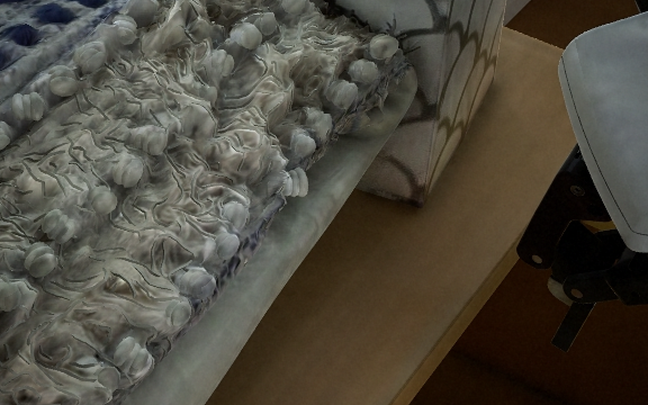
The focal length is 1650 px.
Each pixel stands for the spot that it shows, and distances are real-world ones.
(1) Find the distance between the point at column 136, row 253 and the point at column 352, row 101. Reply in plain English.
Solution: The distance is about 12.9 cm.
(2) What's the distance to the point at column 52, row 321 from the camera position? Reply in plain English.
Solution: Looks like 57.8 cm.
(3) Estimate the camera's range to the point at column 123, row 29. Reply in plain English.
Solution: The depth is 66.5 cm.
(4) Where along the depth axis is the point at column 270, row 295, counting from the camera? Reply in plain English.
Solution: I'd say 65.3 cm.
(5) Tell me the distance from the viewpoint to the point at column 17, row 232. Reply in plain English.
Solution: I'd say 59.3 cm.
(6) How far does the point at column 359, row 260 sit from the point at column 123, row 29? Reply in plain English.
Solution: The distance is about 16.7 cm.
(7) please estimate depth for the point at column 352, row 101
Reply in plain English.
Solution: Maybe 68.8 cm.
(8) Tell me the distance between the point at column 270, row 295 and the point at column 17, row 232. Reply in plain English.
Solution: It's about 11.0 cm.
